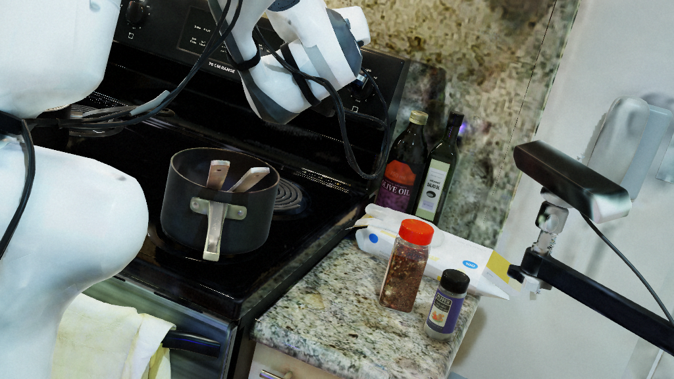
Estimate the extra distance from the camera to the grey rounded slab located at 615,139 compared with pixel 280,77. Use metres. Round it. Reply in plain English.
Just about 0.3 m.
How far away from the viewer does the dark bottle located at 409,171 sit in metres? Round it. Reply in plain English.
Maybe 1.5 m.
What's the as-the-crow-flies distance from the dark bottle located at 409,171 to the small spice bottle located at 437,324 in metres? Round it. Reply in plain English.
0.4 m or so.
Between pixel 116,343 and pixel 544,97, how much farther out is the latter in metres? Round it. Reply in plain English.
I'd say 0.4 m.
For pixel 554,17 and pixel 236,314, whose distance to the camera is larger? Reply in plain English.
Pixel 554,17.
